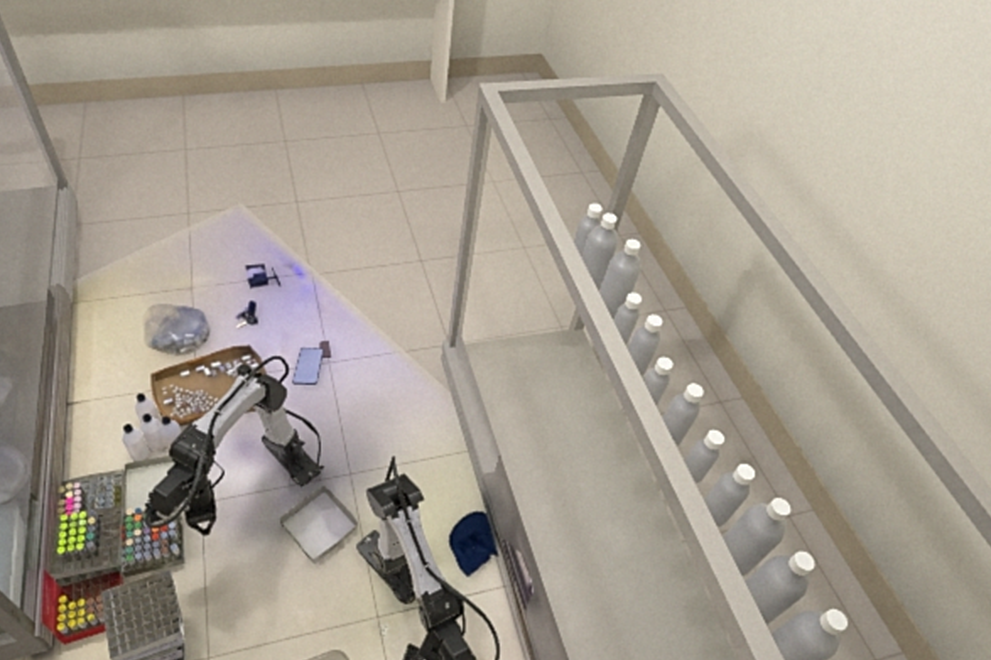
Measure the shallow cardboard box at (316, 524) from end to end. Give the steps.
Real size ≈ 15.6 cm
Edges: (295, 542), (342, 503)
Size in pixels = √((342 − 295)² + (542 − 503)²) = 61 px
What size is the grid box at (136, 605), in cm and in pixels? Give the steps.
Real size ≈ 15.6 cm
Edges: (129, 582), (151, 648)
Size in pixels = √((151 − 129)² + (648 − 582)²) = 70 px
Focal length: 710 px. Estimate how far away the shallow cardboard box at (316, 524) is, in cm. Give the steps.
Distance = focal length × real size ÷ size in pixels = 710 × 15.6 ÷ 61 = 181.6 cm
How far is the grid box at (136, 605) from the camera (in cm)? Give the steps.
Distance = focal length × real size ÷ size in pixels = 710 × 15.6 ÷ 70 = 158.2 cm
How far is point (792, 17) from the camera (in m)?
1.891
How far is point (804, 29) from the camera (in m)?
1.857
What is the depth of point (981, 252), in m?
1.479
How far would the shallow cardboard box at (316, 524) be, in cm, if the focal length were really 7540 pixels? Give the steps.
Distance = focal length × real size ÷ size in pixels = 7540 × 15.6 ÷ 61 = 1928.3 cm
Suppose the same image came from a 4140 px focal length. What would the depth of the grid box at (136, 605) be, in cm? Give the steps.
Distance = focal length × real size ÷ size in pixels = 4140 × 15.6 ÷ 70 = 922.6 cm
